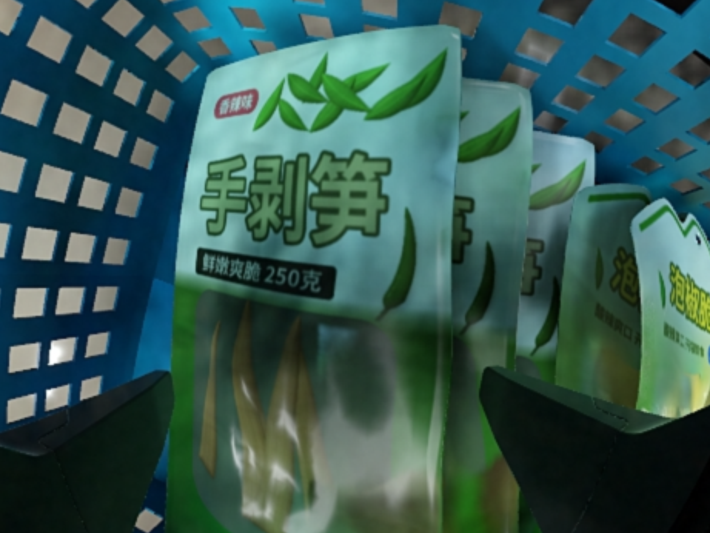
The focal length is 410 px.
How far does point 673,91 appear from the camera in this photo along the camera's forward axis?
94 millimetres

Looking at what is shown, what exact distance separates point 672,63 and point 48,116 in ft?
0.634

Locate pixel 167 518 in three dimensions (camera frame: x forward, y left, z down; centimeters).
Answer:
(13.8, 7.8, 10.9)

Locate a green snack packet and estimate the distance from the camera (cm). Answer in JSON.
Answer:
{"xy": [683, 304], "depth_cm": 13.0}

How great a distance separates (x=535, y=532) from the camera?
0.515ft

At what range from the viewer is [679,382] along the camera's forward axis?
119 mm

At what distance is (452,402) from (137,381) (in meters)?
0.103

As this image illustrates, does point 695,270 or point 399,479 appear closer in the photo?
point 399,479

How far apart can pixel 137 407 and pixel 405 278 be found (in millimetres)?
77

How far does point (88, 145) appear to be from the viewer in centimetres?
12.2

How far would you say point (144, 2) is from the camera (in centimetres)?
11.1

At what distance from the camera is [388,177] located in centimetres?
11.4

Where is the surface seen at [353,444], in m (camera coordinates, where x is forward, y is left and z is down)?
(0.114, 0.000, 0.053)

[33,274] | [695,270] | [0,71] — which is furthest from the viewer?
[695,270]

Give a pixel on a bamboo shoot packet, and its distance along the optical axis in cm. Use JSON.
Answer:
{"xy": [279, 139], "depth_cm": 13.4}

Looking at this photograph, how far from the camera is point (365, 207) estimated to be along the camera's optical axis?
0.387ft

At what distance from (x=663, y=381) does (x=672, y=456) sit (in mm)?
89

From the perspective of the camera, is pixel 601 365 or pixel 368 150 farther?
pixel 601 365

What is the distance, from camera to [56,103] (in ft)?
0.332
